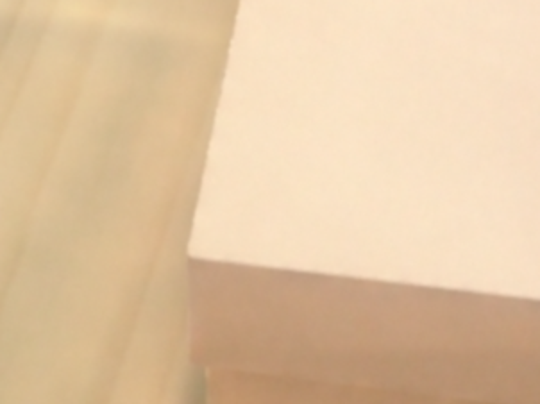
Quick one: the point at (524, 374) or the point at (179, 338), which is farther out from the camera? the point at (179, 338)
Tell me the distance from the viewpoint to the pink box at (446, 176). approx. 23.9 cm
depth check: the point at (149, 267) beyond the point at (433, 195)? yes
